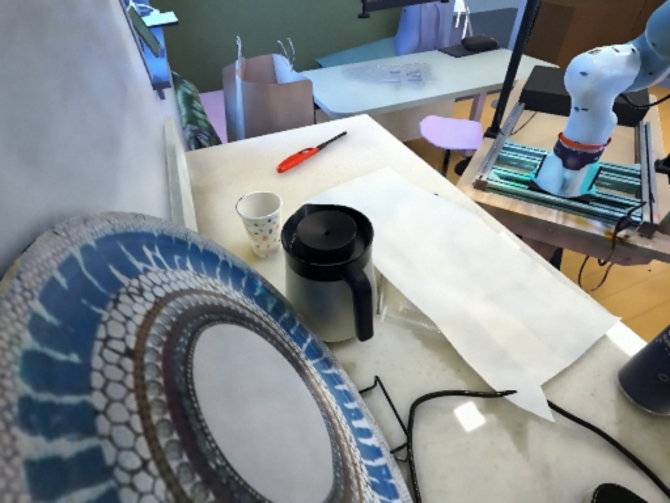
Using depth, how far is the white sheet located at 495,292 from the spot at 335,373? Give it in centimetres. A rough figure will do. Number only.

32

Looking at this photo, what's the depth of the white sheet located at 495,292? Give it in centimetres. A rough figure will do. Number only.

60

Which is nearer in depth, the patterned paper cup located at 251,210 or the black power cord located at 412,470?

black power cord

